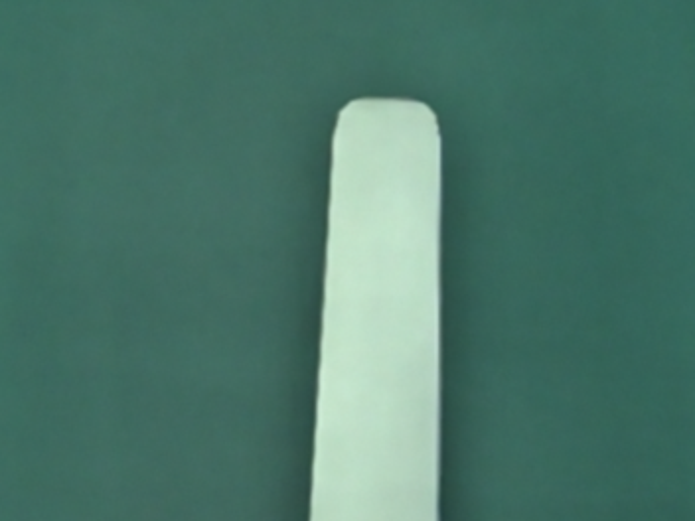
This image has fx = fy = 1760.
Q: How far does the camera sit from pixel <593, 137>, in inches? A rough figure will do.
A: 6 inches
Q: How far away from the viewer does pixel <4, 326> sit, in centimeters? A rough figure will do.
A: 13 centimeters
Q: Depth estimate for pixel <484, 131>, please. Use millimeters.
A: 142 millimeters
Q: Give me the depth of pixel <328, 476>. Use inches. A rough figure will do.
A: 5 inches
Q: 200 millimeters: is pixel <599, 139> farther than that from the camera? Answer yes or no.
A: no
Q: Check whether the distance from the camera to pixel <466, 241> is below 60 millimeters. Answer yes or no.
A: no
